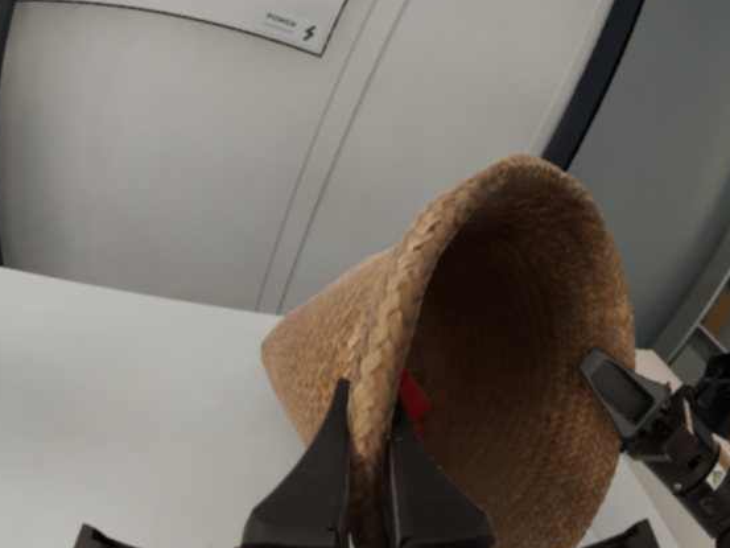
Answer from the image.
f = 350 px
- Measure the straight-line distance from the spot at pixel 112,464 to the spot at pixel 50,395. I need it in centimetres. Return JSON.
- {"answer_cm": 10.0}
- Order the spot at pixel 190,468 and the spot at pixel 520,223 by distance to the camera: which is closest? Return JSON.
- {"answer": "spot at pixel 520,223"}
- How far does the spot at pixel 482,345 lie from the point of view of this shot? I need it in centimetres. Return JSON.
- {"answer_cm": 33.7}
